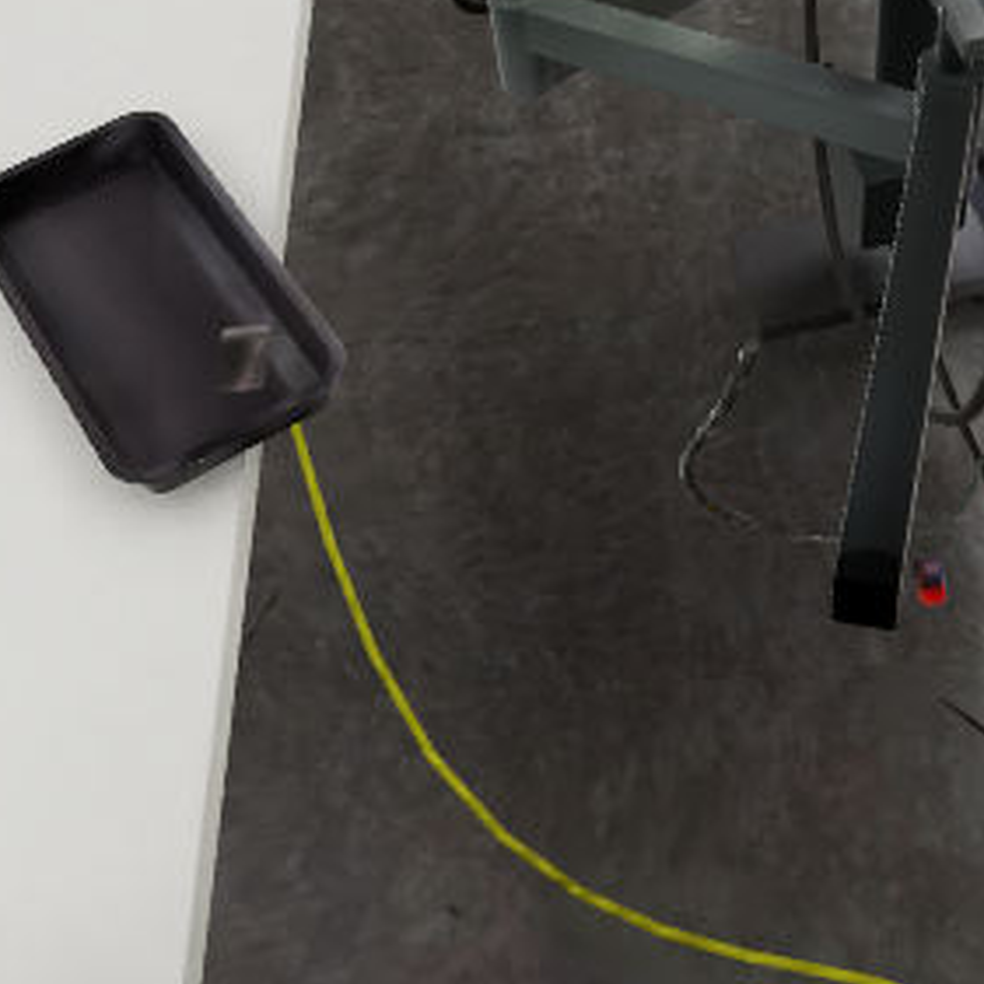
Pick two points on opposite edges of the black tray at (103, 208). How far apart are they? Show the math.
Actual size ≈ 12.0 cm
Edges: (42, 360), (257, 231)
Size in pixels = √((257 - 42)² + (360 - 231)²) = 251 px
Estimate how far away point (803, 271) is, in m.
1.774
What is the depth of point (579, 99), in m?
2.105
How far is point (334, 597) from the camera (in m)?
1.669
